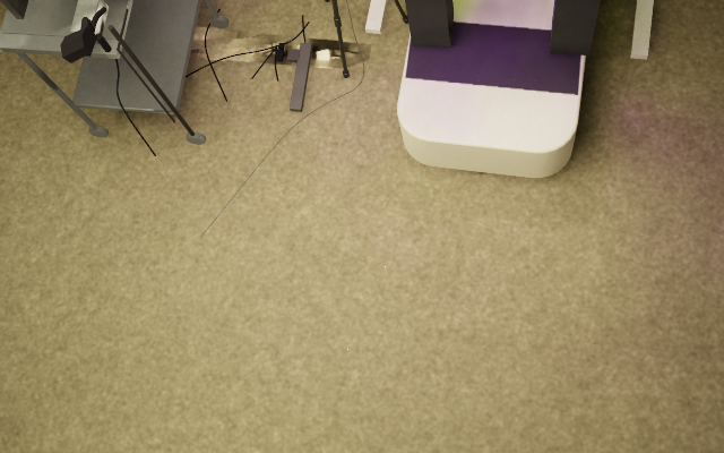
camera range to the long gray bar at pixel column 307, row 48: 12.3 ft.
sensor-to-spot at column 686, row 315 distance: 10.6 ft.
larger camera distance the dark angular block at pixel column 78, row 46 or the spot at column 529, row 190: The spot at column 529, row 190.
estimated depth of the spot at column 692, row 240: 10.9 ft.
